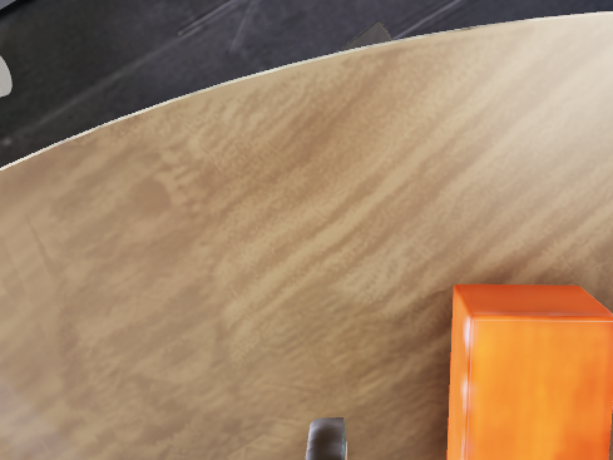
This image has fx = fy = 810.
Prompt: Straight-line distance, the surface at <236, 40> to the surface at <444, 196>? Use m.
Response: Roughly 1.10 meters

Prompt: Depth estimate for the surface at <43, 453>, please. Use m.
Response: Roughly 0.19 meters

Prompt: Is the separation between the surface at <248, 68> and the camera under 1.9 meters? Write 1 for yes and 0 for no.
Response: 1

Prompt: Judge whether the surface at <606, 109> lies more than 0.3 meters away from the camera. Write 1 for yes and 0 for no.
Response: 0

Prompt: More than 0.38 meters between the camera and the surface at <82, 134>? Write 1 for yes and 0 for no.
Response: 0

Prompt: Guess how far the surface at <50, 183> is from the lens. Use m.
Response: Roughly 0.18 meters

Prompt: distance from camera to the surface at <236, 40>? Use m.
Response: Roughly 1.23 meters

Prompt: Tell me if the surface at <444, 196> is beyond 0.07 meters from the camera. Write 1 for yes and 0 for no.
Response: 1

